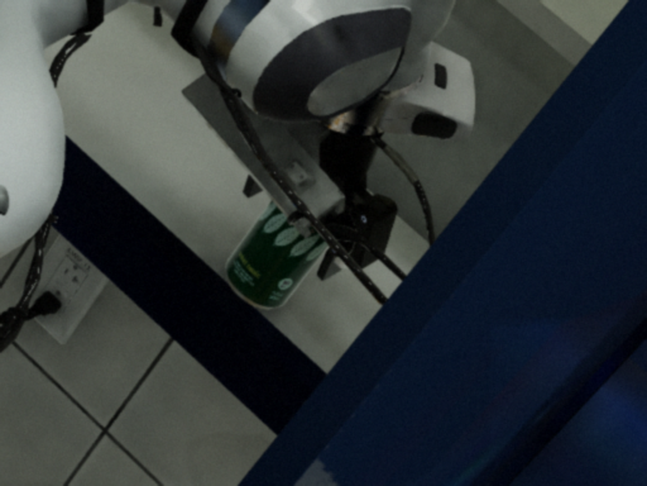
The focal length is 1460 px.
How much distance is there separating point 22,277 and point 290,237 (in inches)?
24.99

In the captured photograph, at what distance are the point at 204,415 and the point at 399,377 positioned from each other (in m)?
0.98

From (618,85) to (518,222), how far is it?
0.07 meters

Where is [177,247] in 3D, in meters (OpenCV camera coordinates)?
(-0.117, 0.004, 1.167)

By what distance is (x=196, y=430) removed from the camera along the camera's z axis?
1613 mm

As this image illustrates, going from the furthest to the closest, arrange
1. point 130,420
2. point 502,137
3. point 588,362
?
point 130,420
point 502,137
point 588,362

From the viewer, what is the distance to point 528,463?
1.06 metres

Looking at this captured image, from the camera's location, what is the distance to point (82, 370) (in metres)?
1.66

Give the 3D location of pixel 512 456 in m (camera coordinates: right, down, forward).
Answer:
(0.137, 0.154, 1.056)

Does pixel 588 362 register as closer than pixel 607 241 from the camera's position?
No

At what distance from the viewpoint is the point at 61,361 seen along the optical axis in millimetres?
1667

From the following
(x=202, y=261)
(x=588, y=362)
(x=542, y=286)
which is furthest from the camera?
(x=202, y=261)

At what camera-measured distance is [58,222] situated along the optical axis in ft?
3.97

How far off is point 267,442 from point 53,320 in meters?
0.28

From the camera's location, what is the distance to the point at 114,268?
119.8 cm

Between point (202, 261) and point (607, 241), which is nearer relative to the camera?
point (607, 241)

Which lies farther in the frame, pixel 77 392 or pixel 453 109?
pixel 77 392

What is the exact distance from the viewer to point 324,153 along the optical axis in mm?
1012

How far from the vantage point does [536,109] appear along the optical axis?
1368mm

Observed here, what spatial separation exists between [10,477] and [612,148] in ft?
4.15

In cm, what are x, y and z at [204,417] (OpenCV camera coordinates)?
(-13.2, 19.1, 160.5)

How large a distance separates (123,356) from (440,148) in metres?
0.46

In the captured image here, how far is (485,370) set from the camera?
768 mm
